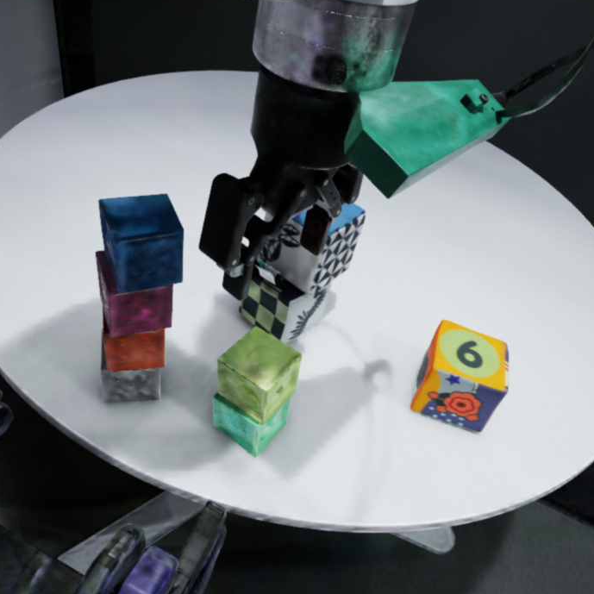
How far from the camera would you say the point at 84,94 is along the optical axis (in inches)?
39.34

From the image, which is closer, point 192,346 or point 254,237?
point 254,237

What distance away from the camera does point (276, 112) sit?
1.100 ft

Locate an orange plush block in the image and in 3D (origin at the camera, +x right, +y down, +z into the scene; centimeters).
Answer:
(472, 369), at (17.7, 7.3, 57.3)

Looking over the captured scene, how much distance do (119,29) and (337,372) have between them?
1347mm

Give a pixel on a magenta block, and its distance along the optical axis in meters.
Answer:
(142, 306), 0.475 meters

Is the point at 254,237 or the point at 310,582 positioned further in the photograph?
the point at 310,582

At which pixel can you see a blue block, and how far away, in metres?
(158, 236), 0.428 metres

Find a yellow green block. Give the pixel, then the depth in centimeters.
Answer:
[255,380], 48.3 centimeters

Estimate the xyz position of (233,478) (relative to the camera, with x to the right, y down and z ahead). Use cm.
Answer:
(-5.9, 16.8, 52.7)

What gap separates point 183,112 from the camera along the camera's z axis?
1016 mm

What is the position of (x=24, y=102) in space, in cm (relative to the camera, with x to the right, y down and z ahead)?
(-72.2, -51.7, 148.4)

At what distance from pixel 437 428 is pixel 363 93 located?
0.407 metres

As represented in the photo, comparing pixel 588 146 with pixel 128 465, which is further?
pixel 588 146

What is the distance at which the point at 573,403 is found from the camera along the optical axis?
2.217ft

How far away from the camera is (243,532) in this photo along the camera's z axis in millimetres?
1232

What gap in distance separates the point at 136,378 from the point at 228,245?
0.801ft

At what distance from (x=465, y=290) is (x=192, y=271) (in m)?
0.376

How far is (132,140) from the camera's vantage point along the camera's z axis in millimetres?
918

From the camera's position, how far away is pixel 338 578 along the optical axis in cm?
120.3

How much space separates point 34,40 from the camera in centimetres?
143.0
